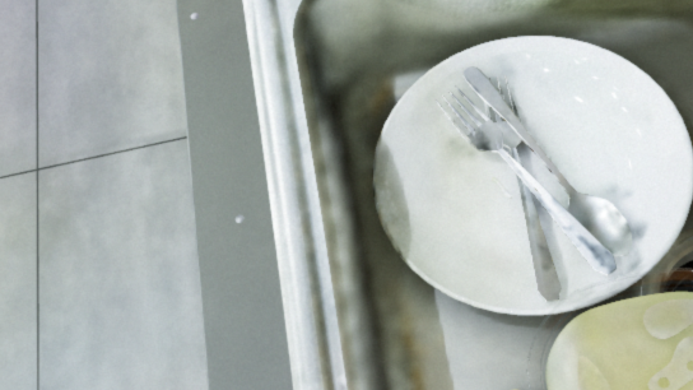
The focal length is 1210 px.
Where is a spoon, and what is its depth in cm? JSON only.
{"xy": [610, 222], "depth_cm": 83.1}
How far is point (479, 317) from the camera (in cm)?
81.5
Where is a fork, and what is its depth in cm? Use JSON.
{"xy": [493, 138], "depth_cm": 85.9}
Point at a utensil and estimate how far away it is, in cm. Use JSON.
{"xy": [545, 283], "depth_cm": 79.1}
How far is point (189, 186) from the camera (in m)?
1.76
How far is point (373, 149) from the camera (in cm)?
89.5
